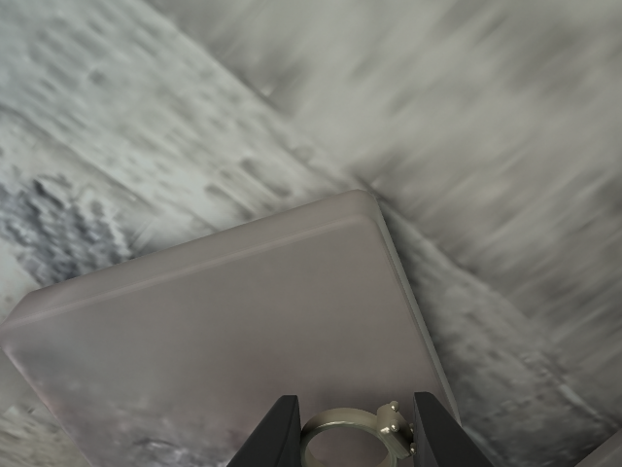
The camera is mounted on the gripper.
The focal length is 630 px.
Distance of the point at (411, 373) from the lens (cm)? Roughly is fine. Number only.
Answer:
12
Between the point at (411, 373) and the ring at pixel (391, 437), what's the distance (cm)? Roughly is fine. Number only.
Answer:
2
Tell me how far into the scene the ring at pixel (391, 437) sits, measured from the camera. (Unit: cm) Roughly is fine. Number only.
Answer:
10
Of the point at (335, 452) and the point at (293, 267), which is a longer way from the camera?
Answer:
point at (335, 452)
